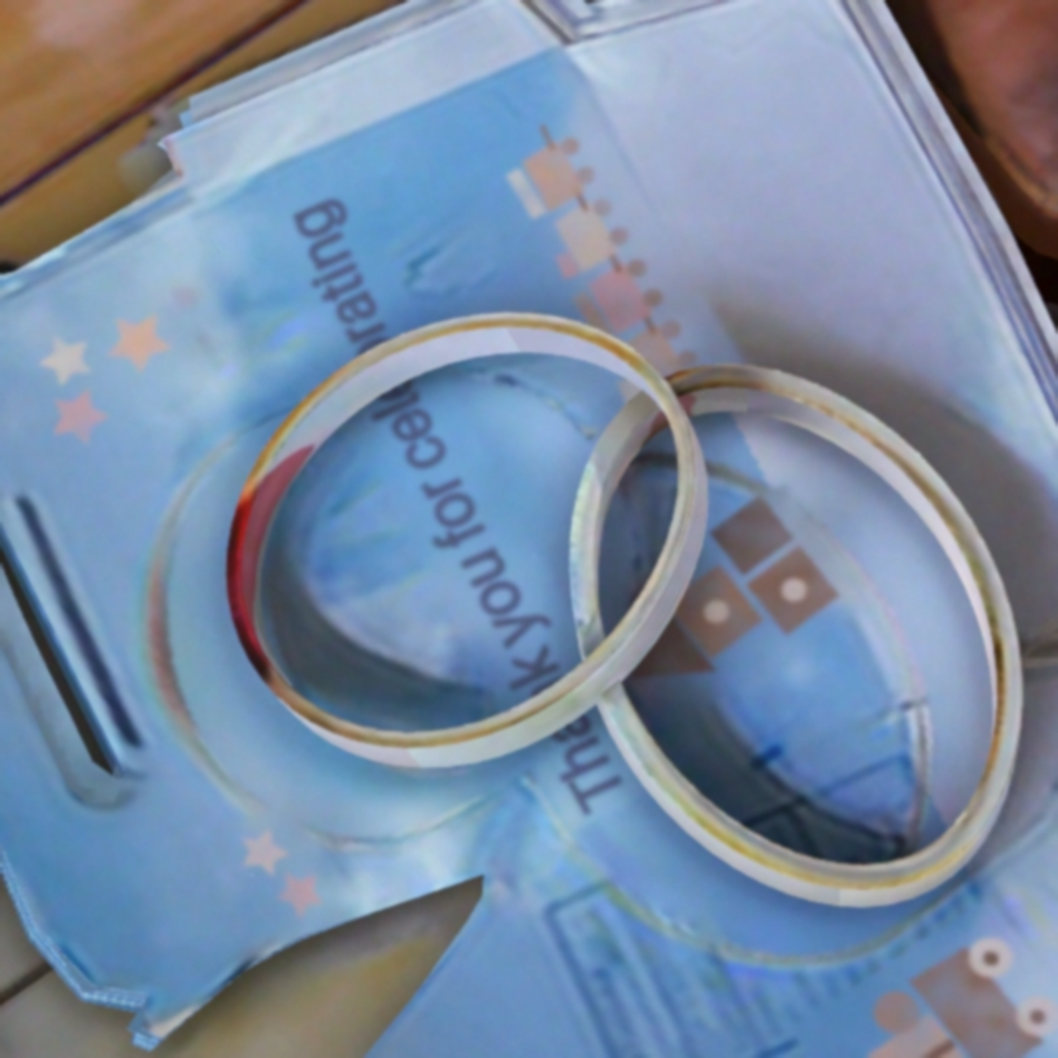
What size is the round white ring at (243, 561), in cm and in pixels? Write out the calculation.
True span: about 8.8 cm
Edge pixels: (291, 712), (644, 358)
Span in the image = sqrt((644 - 291)^2 + (712 - 358)^2) = 500 px
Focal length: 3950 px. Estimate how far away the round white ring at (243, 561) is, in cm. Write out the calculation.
Distance from the camera = focal length * true span / span in the image = 3950 * 8.8 / 500 = 69.5 cm
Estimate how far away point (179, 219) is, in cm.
73.5
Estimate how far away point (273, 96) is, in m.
0.742
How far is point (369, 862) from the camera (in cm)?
68.9
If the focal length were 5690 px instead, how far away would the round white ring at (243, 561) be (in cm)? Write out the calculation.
Distance from the camera = focal length * true span / span in the image = 5690 * 8.8 / 500 = 100.1 cm
